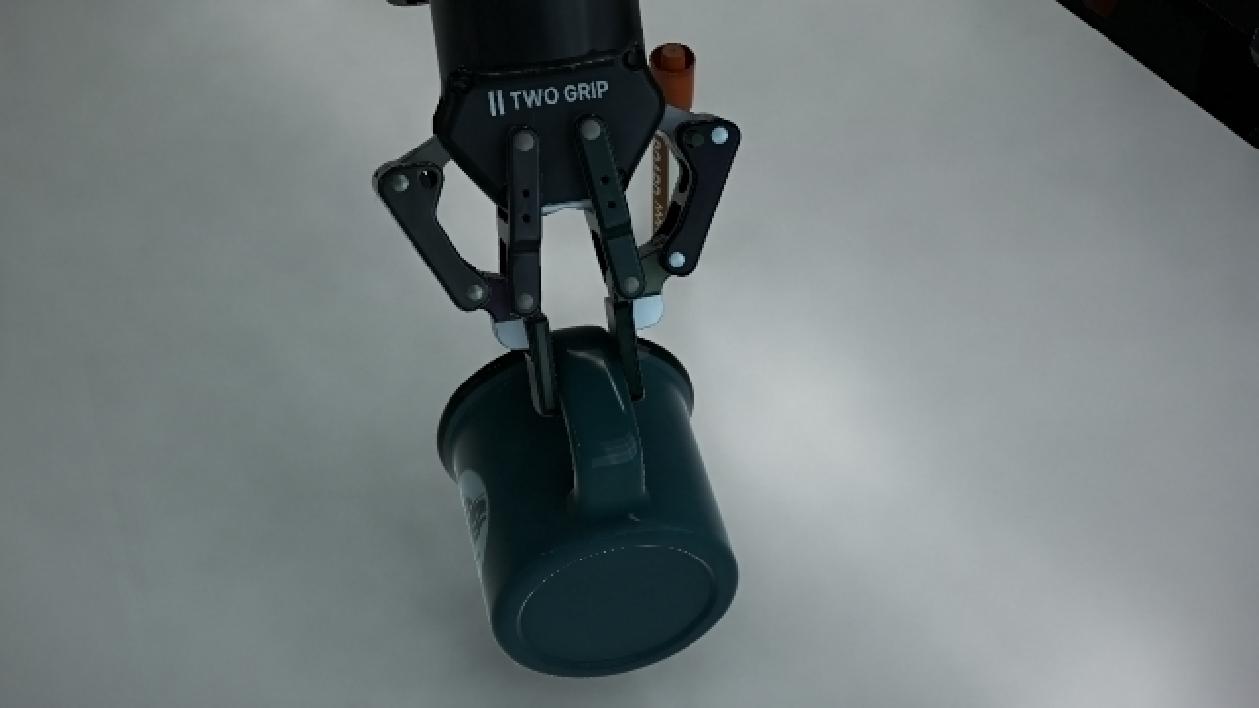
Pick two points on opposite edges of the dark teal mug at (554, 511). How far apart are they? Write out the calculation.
Actual size: about 9.3 cm
Opposite edges: (470, 537), (705, 466)
Size in pixels = sqrt((705 - 470)^2 + (537 - 466)^2) = 245 px
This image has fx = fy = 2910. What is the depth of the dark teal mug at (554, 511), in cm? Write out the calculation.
Distance = focal length * actual size / size in pixels = 2910 * 9.3 / 245 = 110.5 cm
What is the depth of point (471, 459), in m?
1.106
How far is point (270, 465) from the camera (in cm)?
123.6
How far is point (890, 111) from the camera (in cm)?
138.2
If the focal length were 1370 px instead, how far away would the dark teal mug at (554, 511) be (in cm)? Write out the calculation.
Distance = focal length * actual size / size in pixels = 1370 * 9.3 / 245 = 52.0 cm
